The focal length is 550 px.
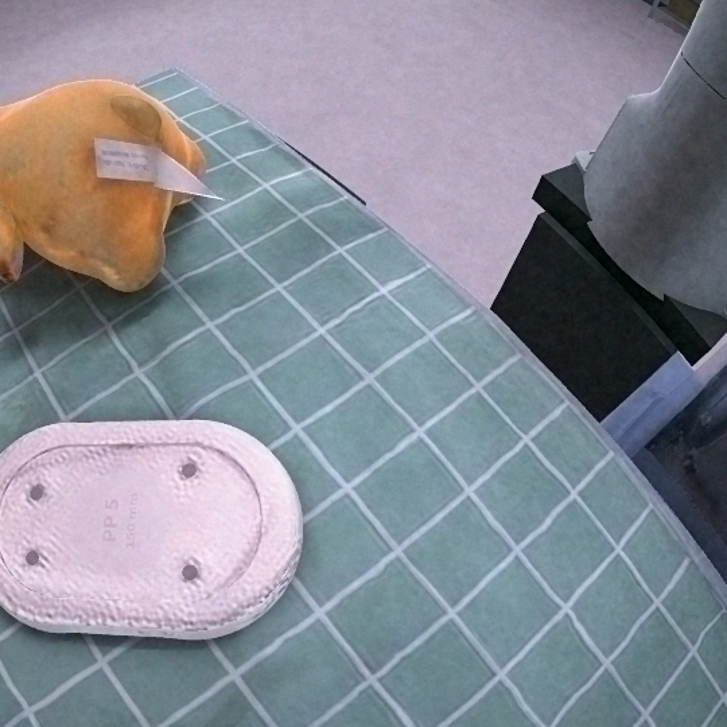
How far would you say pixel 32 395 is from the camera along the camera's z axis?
0.259 m

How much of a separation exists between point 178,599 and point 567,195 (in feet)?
1.185

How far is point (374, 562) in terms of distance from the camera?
241mm

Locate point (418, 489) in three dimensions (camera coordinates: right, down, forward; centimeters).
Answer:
(2.7, 6.0, 26.1)

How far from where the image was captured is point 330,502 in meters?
0.253

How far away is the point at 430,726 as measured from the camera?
0.671 ft

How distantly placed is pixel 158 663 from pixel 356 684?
8.9 centimetres

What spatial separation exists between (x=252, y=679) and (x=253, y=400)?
0.450ft

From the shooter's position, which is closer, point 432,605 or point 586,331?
point 432,605

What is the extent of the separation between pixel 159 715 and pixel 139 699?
12mm

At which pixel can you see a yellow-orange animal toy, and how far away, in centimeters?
(76, 144), 22.5 centimeters

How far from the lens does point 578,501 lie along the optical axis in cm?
27.2

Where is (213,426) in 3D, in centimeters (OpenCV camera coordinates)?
(-7.0, 2.9, 24.7)

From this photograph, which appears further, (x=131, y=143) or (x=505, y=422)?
(x=505, y=422)

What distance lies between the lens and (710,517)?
45.6 centimetres

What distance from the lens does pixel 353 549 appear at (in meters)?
0.243

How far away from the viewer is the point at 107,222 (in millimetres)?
247
